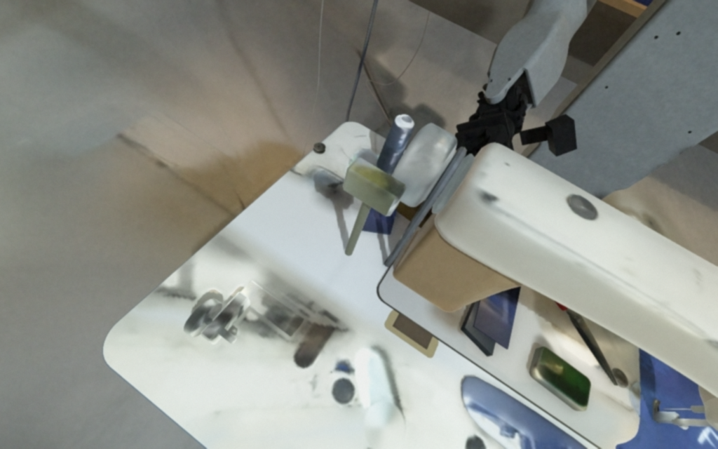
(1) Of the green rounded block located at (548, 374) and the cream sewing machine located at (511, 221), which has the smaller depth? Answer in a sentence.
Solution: The cream sewing machine is in front.
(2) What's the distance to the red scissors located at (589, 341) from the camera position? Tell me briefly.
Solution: Around 16.8 inches.
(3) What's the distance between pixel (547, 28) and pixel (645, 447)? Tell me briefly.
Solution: Best guess: 23.9 inches.
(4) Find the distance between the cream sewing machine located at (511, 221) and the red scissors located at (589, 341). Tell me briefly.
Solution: Roughly 12.8 inches.
